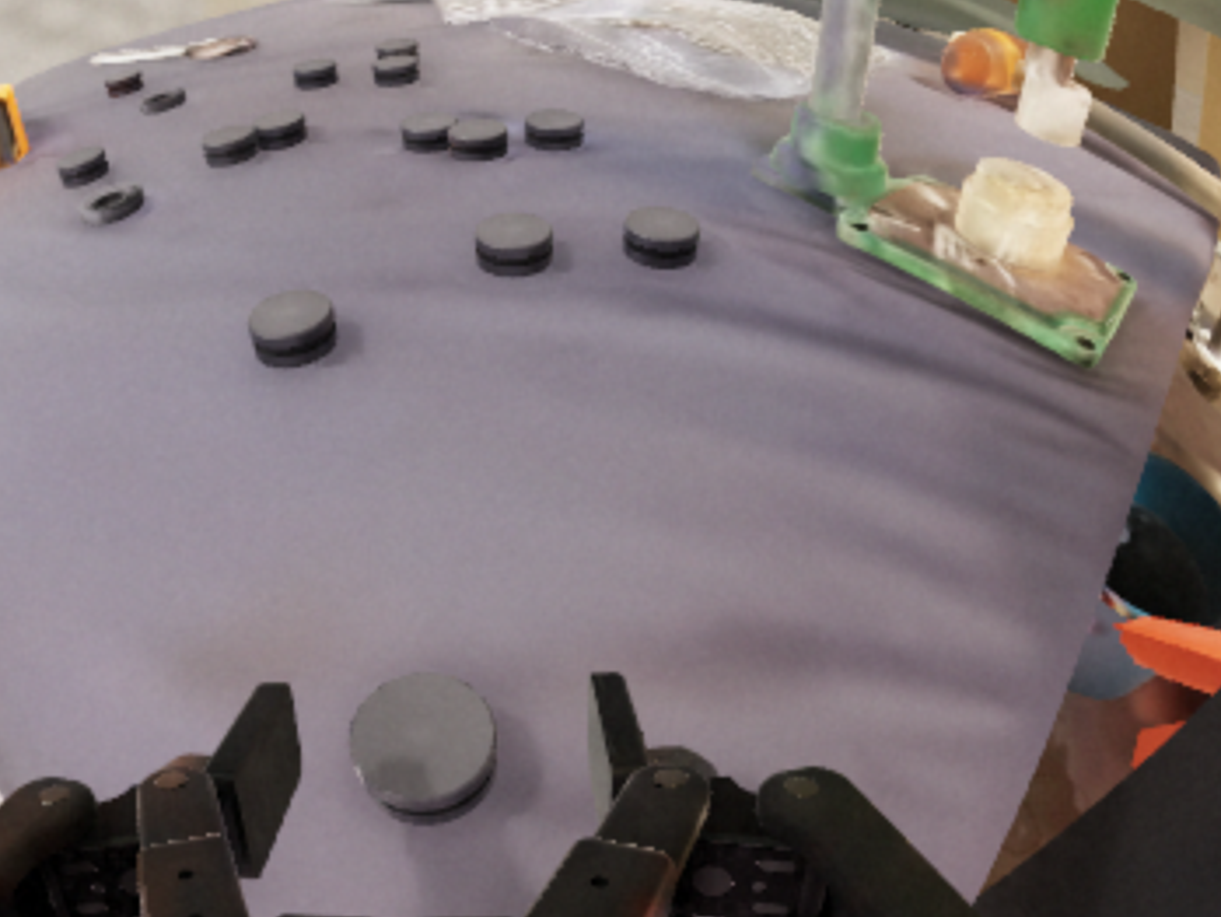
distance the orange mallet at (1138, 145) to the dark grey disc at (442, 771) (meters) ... 0.674
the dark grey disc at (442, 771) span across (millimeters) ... 33
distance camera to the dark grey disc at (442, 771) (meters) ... 0.177
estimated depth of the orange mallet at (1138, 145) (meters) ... 0.467
